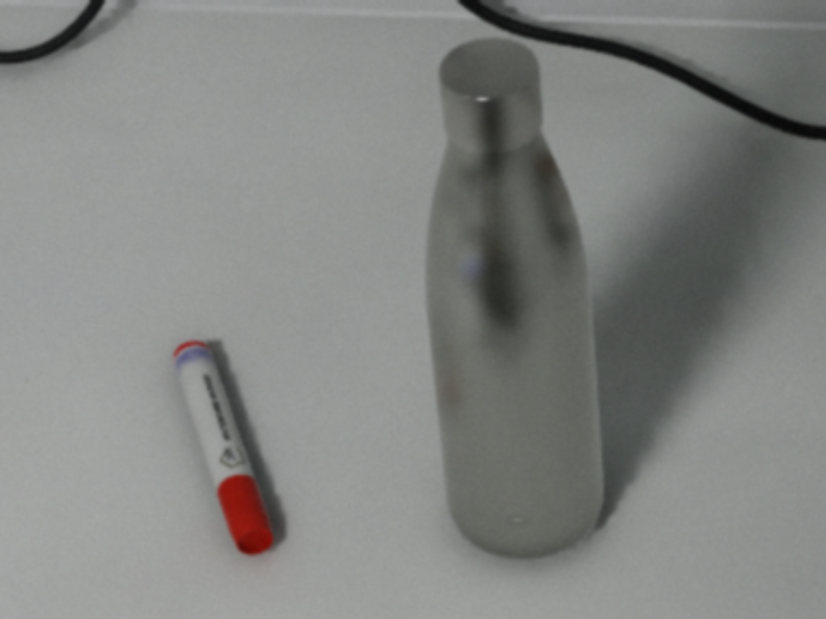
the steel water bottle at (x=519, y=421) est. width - 0.07 meters
